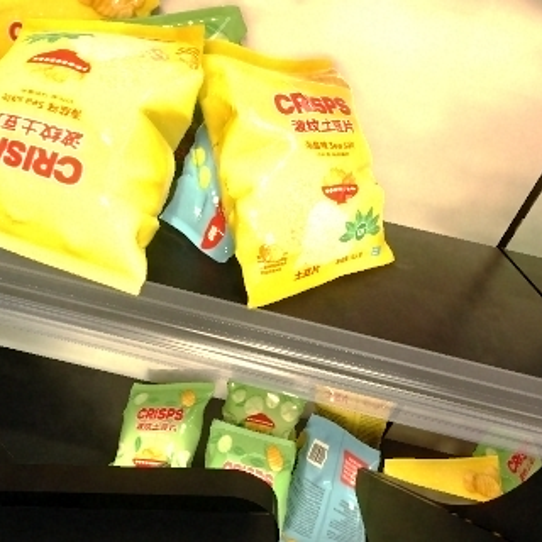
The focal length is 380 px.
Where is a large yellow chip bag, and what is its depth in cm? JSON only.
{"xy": [305, 214], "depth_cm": 31.7}
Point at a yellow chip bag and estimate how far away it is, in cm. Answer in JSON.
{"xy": [126, 92], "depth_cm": 26.8}
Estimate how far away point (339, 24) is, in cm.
41.2
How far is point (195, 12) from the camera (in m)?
0.394
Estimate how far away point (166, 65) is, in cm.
28.1
